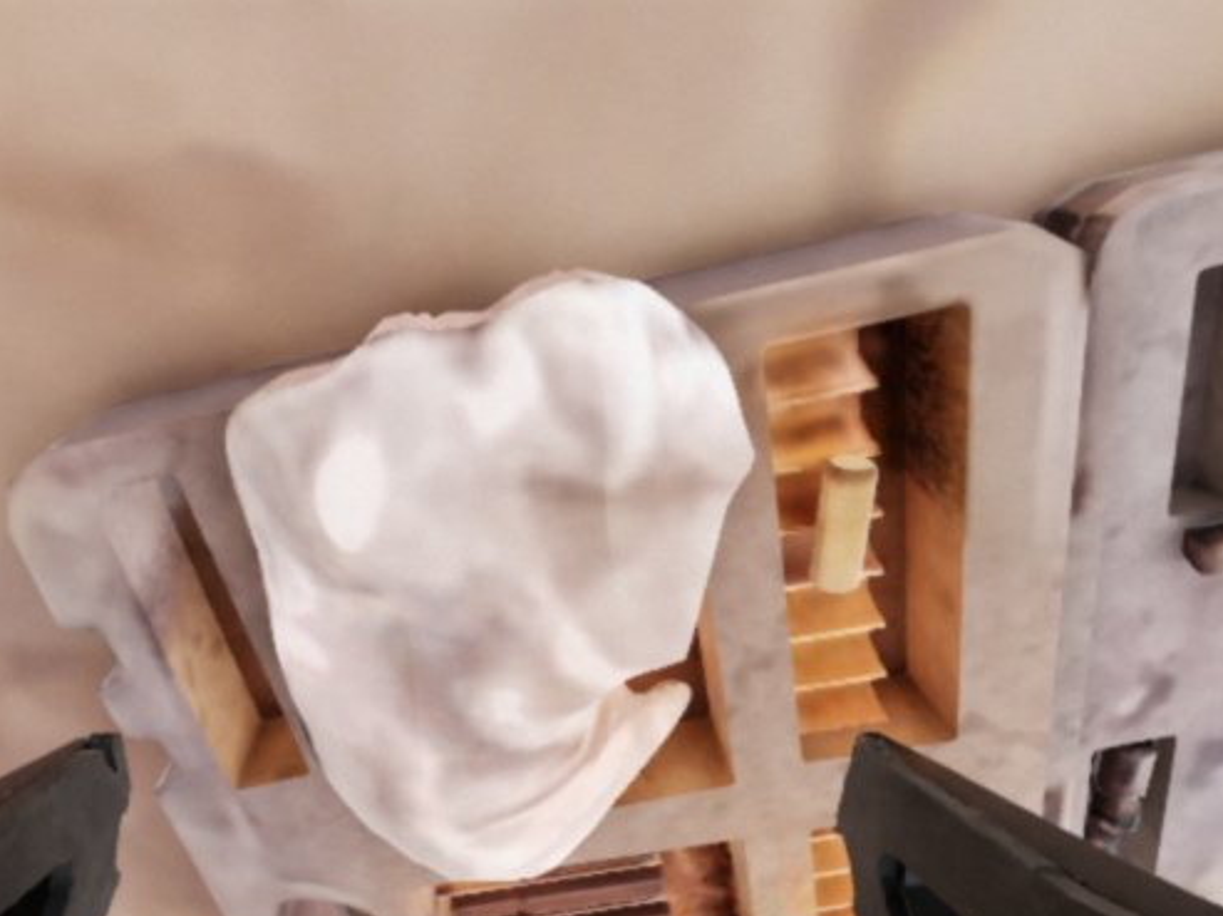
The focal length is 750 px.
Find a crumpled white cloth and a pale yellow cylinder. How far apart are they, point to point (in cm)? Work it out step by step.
Crumpled white cloth: at (519, 525), depth ≈ 10.6 cm
Pale yellow cylinder: at (827, 574), depth ≈ 14.3 cm
Difference in the image plane ≈ 6.1 cm
Depth difference = 14.3 - 10.6 = 3.7 cm
Straight-line distance = √(difference in the image plane² + depth difference²) = √(6.1² + 3.7²) = 7.1 cm
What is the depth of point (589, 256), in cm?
14.6
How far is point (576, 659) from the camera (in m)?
0.11
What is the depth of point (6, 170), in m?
0.14
